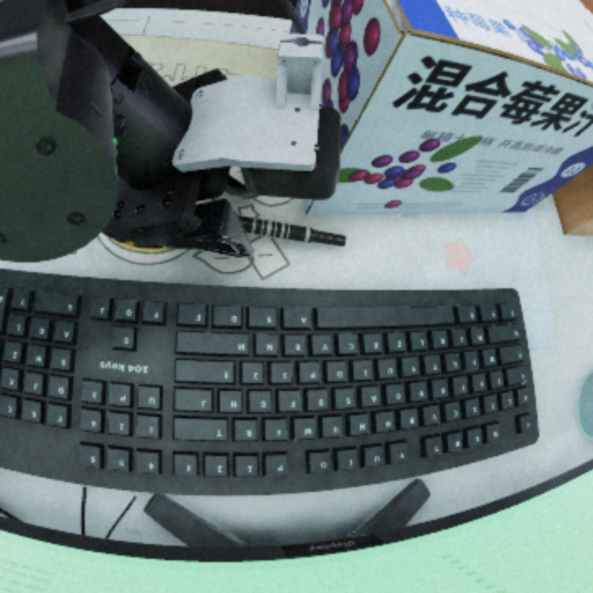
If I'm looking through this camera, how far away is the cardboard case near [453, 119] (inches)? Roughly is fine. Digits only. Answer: 8
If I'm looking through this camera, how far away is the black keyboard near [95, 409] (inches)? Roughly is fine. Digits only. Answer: 9
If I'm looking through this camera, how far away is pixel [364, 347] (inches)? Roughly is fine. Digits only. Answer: 11
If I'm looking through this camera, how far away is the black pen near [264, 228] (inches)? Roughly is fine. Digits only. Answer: 11
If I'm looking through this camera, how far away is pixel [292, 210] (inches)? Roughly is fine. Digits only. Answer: 12
